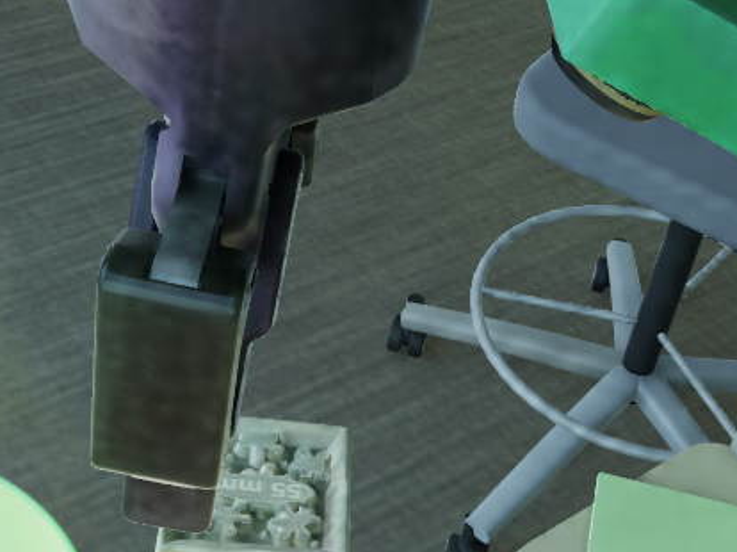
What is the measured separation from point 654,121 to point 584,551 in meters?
0.51

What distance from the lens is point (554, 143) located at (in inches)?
62.43

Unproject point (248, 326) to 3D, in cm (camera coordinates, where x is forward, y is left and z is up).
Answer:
(31.6, 2.7, -1.1)

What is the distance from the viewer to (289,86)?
0.28 m

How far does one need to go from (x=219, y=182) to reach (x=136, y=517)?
10.3cm

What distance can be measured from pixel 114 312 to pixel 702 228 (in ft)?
4.36

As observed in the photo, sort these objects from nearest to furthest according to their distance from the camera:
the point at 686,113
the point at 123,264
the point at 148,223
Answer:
the point at 686,113 → the point at 123,264 → the point at 148,223

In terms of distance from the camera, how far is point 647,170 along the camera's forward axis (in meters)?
1.54

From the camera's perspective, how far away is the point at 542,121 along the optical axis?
62.45 inches

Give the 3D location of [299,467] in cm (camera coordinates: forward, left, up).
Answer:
(43.5, 2.1, -5.9)

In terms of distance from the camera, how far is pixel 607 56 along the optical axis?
0.24 m

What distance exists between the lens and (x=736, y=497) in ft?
4.75

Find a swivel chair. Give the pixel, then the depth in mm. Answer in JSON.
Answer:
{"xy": [657, 164], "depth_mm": 1536}

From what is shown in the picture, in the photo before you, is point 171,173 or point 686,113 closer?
point 686,113

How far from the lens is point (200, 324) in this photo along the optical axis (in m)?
0.27

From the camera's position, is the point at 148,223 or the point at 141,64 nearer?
the point at 141,64

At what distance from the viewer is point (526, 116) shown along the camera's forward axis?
160.8 centimetres

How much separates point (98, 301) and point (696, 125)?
0.377ft
